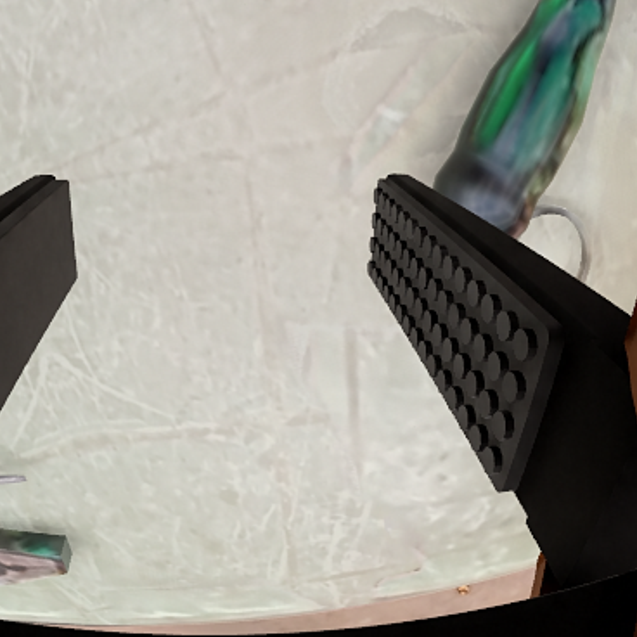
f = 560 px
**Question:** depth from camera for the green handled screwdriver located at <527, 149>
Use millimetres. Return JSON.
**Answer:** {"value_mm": 143}

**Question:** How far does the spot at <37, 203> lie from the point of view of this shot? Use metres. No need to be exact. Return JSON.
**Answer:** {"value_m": 0.08}

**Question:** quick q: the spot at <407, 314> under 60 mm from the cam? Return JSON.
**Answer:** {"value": false}

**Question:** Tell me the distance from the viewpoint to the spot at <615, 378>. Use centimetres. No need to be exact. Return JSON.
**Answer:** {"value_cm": 4}

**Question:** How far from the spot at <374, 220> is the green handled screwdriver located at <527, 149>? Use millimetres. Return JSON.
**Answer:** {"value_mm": 67}

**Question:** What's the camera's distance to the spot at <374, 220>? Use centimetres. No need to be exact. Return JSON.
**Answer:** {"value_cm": 10}

